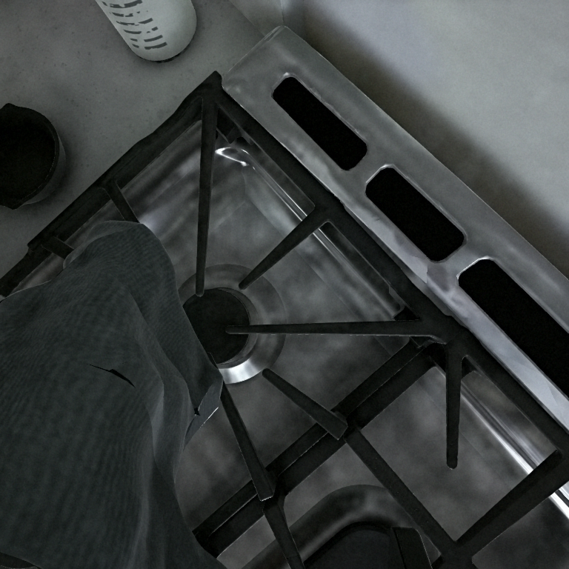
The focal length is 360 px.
How much larger is the depth of the point at (44, 141) than that of the point at (415, 32)? Answer: 13.8 cm
How much larger is the depth of the point at (536, 373) than that of the point at (18, 378)? Answer: 14.4 cm
How much larger is the depth of the point at (294, 282) than that of the point at (562, 103)? Answer: 17.3 cm
Kindly provide the distance between the point at (44, 141) and the point at (536, 373). Answer: 45.9 cm
Give me the range from the camera to the point at (417, 45). Answer: 22.1 cm
